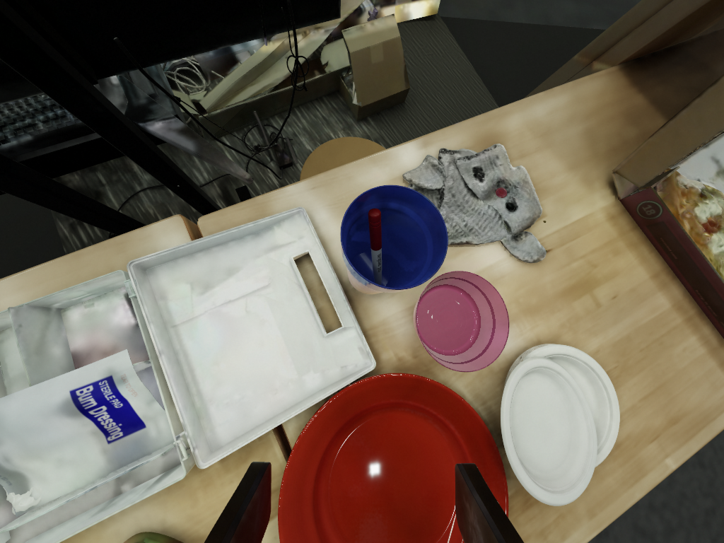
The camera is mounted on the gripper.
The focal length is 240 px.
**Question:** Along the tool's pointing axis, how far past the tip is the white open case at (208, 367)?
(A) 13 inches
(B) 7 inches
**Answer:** (B)

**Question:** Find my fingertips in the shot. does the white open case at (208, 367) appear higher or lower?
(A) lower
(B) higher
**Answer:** (B)

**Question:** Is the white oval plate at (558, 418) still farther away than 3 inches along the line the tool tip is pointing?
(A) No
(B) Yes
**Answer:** (B)

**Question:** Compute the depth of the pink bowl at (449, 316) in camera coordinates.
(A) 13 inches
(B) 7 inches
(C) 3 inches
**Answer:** (A)

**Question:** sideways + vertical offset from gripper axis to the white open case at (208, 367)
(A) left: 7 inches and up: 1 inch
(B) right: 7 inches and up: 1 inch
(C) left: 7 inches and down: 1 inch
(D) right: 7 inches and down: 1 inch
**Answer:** (C)

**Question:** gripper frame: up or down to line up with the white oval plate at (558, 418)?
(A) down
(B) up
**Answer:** (A)

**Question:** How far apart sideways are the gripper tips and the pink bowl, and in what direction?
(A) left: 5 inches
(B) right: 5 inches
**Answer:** (B)

